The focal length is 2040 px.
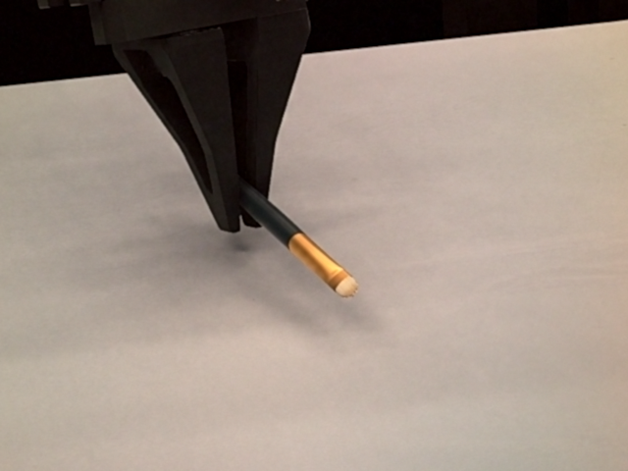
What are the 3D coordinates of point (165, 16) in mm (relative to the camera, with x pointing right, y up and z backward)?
(-49, 72, -674)

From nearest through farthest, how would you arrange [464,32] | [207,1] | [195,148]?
1. [207,1]
2. [195,148]
3. [464,32]

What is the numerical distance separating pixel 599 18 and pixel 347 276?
2.691 ft

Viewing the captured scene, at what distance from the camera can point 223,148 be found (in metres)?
0.70

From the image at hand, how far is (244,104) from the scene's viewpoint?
735mm

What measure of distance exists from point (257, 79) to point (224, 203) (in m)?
0.05

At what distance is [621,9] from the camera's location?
1432 mm

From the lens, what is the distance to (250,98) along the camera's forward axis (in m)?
0.70

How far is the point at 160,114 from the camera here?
0.73m

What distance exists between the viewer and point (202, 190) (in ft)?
2.39

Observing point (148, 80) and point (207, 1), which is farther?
point (148, 80)

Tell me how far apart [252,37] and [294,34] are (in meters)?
0.01

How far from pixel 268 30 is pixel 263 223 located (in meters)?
0.07

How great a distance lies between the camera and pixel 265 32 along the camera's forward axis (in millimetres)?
686

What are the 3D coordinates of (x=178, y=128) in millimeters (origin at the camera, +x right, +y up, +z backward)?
(-48, 38, -725)

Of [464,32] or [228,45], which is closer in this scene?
[228,45]

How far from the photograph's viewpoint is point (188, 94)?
0.69 metres

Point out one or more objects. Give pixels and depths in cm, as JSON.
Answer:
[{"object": "makeup brush", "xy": [324, 267], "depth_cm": 65.7}]
